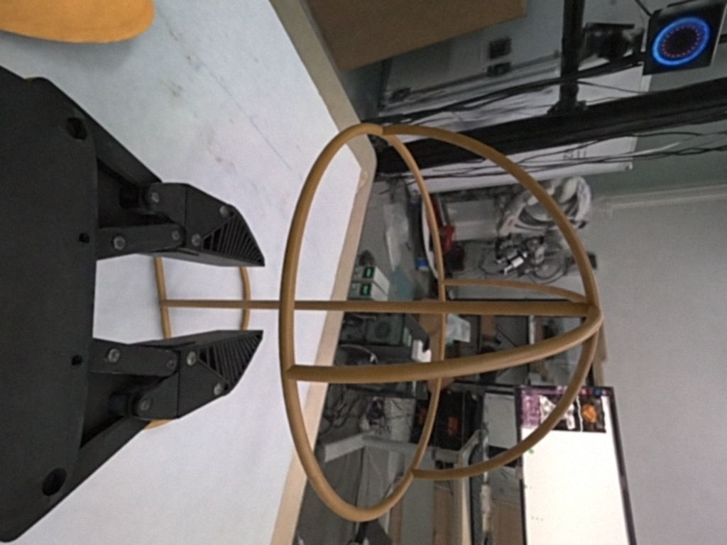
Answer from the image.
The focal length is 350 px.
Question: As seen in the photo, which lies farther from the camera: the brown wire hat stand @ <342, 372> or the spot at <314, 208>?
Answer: the spot at <314, 208>

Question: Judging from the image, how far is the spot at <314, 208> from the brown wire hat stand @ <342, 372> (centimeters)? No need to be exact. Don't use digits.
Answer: thirty-five centimetres

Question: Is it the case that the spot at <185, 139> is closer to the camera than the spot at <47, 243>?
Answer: no

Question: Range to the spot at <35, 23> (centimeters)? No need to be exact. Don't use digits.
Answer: seventeen centimetres

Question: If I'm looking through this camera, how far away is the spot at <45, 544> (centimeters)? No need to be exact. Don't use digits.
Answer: eighteen centimetres

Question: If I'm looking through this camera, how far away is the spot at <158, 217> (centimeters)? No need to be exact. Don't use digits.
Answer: twelve centimetres

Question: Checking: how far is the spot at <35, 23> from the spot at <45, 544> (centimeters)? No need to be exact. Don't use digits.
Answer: twenty-six centimetres

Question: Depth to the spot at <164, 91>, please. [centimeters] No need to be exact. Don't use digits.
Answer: twenty-five centimetres

